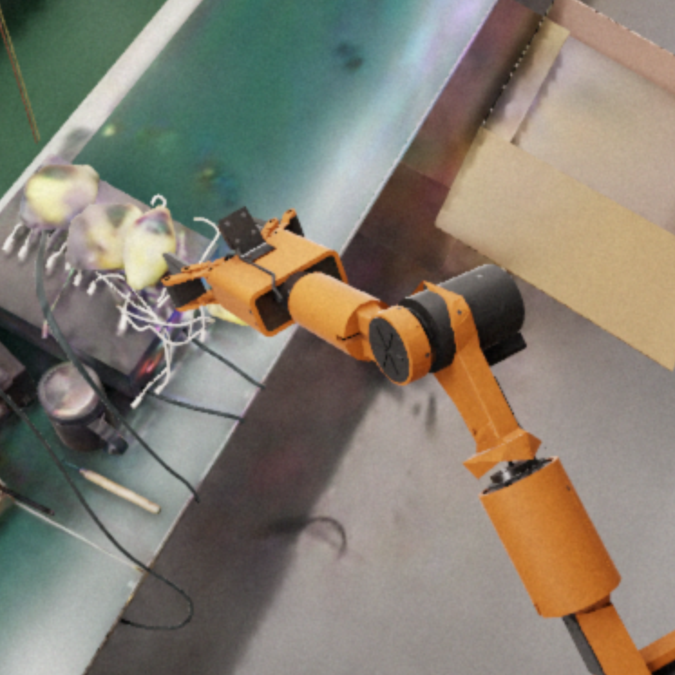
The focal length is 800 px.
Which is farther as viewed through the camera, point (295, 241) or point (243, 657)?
point (243, 657)

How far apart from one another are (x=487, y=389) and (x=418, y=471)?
132.5 centimetres

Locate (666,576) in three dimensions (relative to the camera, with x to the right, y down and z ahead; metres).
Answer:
(0.769, 0.556, 1.794)

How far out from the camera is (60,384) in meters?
0.875

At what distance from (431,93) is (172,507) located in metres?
0.759

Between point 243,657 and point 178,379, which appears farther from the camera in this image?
point 243,657

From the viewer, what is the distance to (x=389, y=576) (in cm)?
170.4

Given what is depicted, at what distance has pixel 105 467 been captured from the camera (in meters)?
0.983

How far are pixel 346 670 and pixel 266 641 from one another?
177 millimetres

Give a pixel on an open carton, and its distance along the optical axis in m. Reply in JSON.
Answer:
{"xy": [641, 279], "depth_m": 1.681}

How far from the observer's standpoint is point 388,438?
1.833 m

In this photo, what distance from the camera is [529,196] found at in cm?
172.1

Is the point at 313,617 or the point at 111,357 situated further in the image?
the point at 313,617

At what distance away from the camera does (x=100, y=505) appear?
0.963 metres

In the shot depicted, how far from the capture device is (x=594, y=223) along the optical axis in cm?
172.1

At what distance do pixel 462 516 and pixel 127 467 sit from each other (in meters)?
0.995

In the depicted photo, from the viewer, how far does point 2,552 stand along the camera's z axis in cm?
92.5

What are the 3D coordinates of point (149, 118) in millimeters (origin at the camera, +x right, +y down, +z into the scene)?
(-270, -312, 1197)
